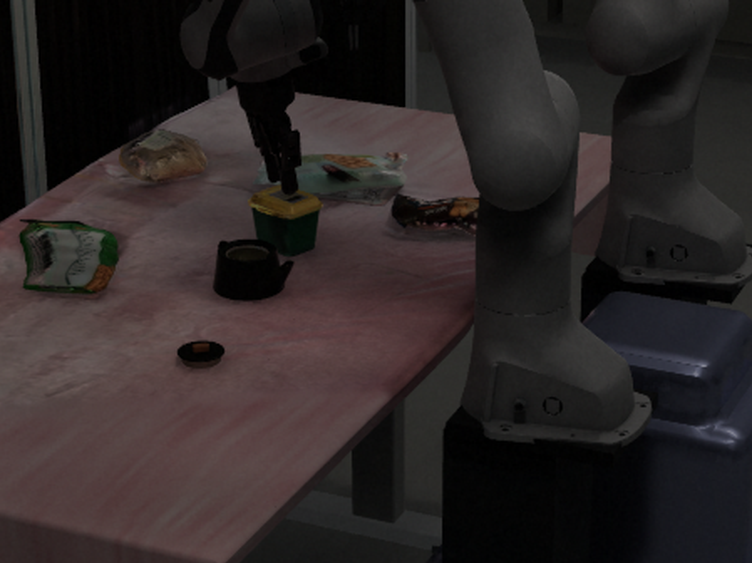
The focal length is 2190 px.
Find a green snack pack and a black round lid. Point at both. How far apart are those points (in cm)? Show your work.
Green snack pack: at (77, 268), depth ≈ 293.4 cm
Black round lid: at (203, 352), depth ≈ 271.6 cm
Offset in the image plane ≈ 21.7 cm
Depth offset = 293.4 - 271.6 = 21.8 cm
Straight-line distance = sqrt(offset in the image plane^2 + depth offset^2) = sqrt(21.7^2 + 21.8^2) = 30.8 cm
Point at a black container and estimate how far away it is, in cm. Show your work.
Location: (250, 280)
Edge pixels: (214, 270), (291, 270)
Apparent span = 291 - 214 = 77 px
Real span ≈ 10.3 cm
Distance from the camera = focal length * real span / apparent span = 2190 * 10.3 / 77 = 292.9 cm
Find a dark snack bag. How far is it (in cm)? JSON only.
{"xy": [461, 211], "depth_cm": 307.1}
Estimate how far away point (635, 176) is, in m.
2.90
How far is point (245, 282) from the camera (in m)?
2.88
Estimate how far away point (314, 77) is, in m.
2.89
